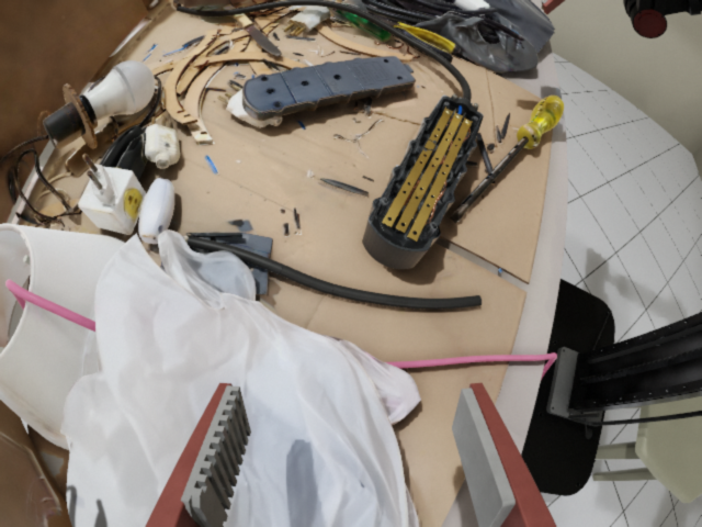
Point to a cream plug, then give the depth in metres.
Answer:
(168, 153), 0.253 metres

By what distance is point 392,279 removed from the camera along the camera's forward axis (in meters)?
0.254

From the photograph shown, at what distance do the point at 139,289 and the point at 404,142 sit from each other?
25.6 cm

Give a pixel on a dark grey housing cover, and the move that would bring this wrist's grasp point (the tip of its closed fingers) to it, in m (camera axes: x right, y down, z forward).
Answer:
[326, 86], offset (-0.023, -0.209, 0.198)

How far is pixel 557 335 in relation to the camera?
2.536 feet

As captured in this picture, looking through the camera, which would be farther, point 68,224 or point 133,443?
point 68,224

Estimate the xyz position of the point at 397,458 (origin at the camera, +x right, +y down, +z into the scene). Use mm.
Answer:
(25, 106, 169)

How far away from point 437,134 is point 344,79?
11.1 cm

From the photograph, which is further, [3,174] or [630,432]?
[630,432]

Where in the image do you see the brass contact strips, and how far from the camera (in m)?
[463, 131], 0.269 m

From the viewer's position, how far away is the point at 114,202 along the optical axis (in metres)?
0.210

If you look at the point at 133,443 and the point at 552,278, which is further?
the point at 552,278

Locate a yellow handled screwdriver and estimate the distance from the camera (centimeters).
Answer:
[548, 104], 32.8 centimeters

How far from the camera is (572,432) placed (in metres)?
0.677

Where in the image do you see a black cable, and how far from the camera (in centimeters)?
(473, 300), 24.8 centimeters

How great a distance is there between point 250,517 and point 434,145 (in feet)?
0.878

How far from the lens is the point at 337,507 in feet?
0.419

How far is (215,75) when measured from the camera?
32.1cm

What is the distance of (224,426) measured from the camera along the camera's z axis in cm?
7.9

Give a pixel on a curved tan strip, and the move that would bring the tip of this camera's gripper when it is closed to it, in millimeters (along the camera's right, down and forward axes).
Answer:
(321,30), offset (-36, -336, 273)

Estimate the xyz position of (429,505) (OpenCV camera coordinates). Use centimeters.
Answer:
(5.3, 16.3, 19.3)

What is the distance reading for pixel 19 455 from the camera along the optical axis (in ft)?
0.447
